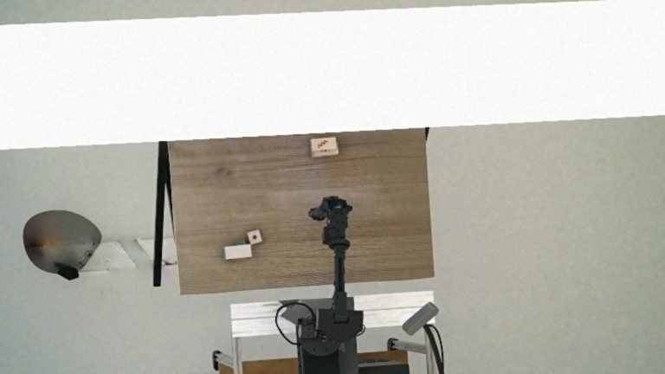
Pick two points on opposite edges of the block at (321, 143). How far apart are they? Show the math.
Actual span ≈ 6.1 cm
Edges: (311, 145), (335, 142)
Span in the image = √((335 − 311)² + (145 − 142)²) = 24 px
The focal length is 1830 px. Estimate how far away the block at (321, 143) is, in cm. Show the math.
Distance from the camera = focal length × actual span ÷ span in the image = 1830 × 6.1 ÷ 24 = 465.1 cm
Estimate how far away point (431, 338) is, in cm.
416.2
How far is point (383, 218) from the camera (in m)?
4.476
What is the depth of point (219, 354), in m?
4.778
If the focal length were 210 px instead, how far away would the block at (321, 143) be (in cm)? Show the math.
Distance from the camera = focal length × actual span ÷ span in the image = 210 × 6.1 ÷ 24 = 53.4 cm
